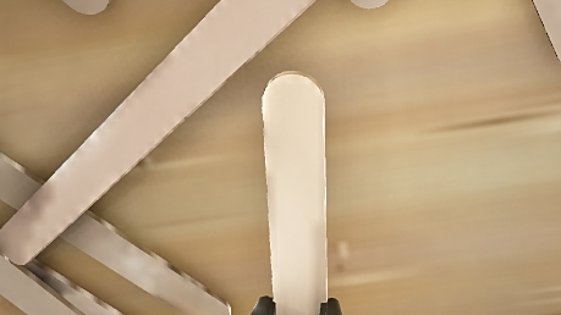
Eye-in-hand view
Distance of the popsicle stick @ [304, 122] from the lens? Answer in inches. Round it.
It's roughly 4 inches from the lens.
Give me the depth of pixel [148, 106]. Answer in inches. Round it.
Looks like 5 inches.
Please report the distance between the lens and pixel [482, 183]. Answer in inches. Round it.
I'd say 6 inches.
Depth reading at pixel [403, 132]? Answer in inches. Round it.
6 inches or so.
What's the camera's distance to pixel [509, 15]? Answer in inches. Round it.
Its depth is about 5 inches.
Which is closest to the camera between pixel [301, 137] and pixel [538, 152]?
Pixel [301, 137] is closest.
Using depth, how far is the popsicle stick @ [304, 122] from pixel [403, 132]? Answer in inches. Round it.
Around 2 inches.
